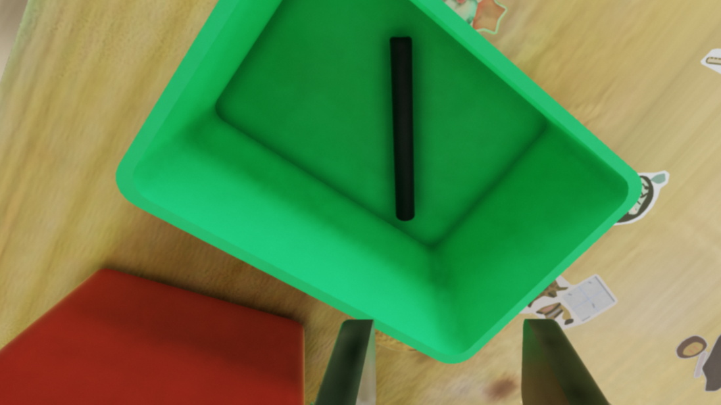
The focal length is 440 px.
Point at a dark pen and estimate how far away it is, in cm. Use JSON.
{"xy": [400, 66], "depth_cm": 18.7}
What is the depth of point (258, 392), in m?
0.198
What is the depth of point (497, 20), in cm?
19.6
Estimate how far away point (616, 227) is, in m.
0.252
